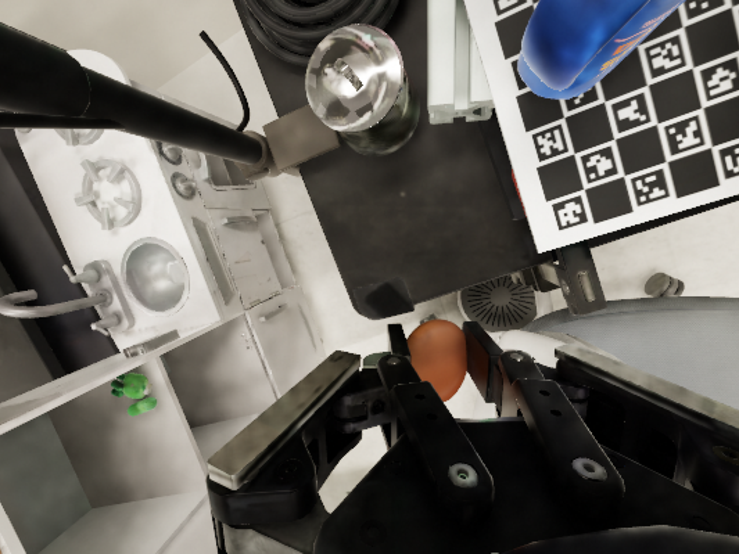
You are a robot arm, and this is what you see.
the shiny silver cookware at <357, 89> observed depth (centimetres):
19
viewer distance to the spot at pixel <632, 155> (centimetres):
18
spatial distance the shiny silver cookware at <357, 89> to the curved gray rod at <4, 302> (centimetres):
77
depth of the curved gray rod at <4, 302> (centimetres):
60
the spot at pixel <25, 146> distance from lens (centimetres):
72
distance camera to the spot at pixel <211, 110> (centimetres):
110
